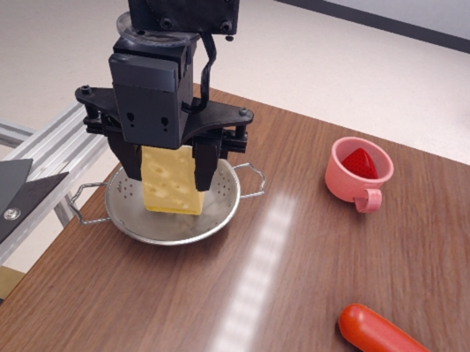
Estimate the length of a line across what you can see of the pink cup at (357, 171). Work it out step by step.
Real span ~ 6.6 cm
Opposite edges: (346, 201), (369, 141)
Span in pixels = sqrt((369 - 346)**2 + (201 - 141)**2) = 64 px
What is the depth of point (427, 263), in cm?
27.9
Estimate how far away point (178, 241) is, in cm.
21.2
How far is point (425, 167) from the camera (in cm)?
36.9
